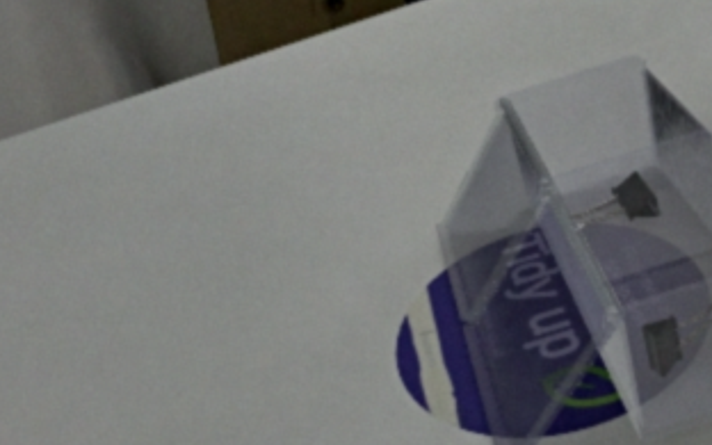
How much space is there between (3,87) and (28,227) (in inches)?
20.95

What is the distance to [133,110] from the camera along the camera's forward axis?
690mm

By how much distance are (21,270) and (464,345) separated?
30.2cm

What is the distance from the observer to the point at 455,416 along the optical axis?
287mm

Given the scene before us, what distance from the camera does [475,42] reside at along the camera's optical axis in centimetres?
58.5

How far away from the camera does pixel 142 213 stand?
1.710 feet

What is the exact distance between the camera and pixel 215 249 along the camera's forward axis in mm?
452

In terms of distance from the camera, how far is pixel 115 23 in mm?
1606

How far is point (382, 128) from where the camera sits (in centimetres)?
51.3

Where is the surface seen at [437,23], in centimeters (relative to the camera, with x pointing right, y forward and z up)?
(6.7, 64.2, 15.2)

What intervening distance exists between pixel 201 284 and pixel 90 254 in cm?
10.2

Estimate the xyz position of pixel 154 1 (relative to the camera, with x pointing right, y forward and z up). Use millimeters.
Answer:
(-441, 2004, 496)

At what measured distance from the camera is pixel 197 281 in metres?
0.430

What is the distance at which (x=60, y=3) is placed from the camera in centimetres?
134.9

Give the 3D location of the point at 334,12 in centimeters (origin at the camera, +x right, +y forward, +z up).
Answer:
(-2.4, 133.2, 32.6)
